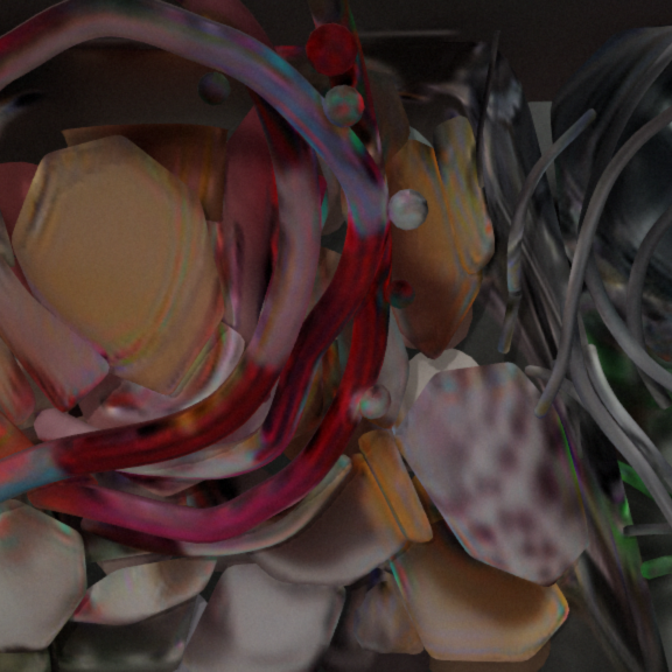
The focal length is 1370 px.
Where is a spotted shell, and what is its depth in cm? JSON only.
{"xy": [513, 525], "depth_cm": 34.0}
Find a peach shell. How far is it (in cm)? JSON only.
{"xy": [96, 258], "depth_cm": 34.1}
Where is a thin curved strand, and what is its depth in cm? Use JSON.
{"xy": [653, 366], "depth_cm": 30.2}
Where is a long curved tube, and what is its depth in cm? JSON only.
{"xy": [103, 512], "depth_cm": 33.3}
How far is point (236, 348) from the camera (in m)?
0.352
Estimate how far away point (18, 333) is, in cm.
33.4
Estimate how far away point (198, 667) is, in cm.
34.3
